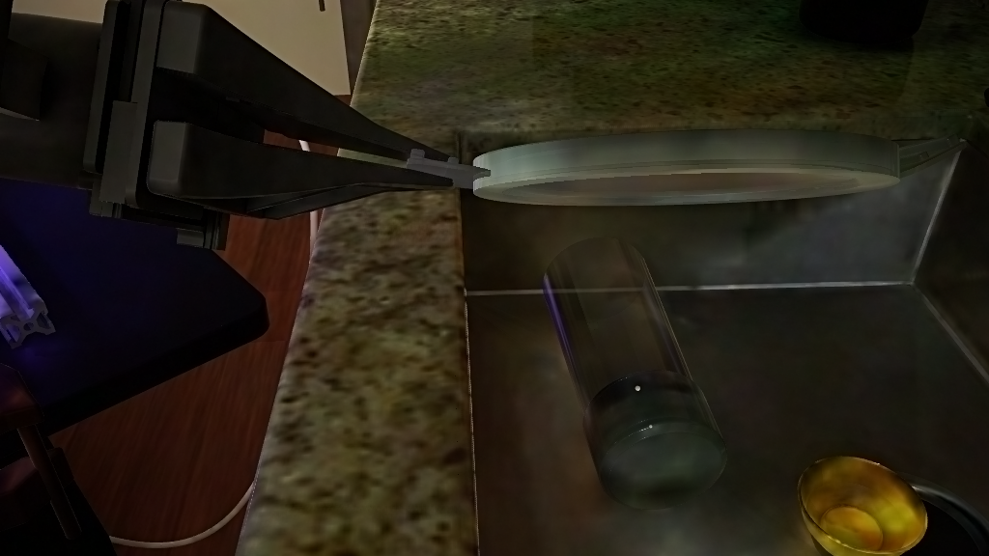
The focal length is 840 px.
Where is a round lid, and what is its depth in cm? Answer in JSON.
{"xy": [671, 158], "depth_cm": 25.4}
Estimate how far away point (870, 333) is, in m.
0.65
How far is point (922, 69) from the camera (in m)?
0.70
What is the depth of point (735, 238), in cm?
67.9
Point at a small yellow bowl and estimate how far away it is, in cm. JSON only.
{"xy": [849, 524], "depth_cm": 49.2}
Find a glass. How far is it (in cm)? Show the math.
Position in the image: (636, 394)
Endpoints: (576, 395), (680, 351)
Span in pixels = √((680 − 576)² + (395 − 351)²) = 113 px
Real span ≈ 7.2 cm
Depth = focal length × real span ÷ span in pixels = 840 × 7.2 ÷ 113 = 53.5 cm
